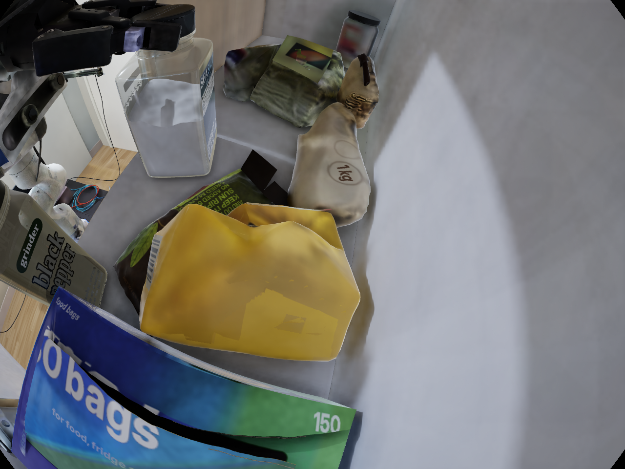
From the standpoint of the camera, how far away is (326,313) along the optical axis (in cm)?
13.9

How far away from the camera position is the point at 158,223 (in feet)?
0.67

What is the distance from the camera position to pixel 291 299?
128 millimetres

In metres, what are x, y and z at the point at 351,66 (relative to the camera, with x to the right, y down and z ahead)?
(0.046, -0.197, 0.261)

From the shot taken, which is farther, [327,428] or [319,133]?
[319,133]

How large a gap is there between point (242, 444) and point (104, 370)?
3.00 inches

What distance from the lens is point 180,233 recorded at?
10.8 centimetres

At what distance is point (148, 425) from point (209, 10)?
45.5 cm

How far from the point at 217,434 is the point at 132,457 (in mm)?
44

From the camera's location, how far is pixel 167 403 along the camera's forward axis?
0.09 meters

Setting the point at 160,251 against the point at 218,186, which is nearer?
the point at 160,251

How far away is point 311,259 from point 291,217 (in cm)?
5.0

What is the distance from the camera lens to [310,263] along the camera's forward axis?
136 mm

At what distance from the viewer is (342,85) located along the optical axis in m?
0.28

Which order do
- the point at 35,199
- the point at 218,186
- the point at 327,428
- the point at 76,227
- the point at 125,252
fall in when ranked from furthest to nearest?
the point at 76,227 > the point at 35,199 > the point at 218,186 > the point at 125,252 > the point at 327,428

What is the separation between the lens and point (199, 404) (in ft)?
0.30

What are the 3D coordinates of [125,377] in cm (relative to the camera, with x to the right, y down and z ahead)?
(-8.8, 6.7, 8.8)
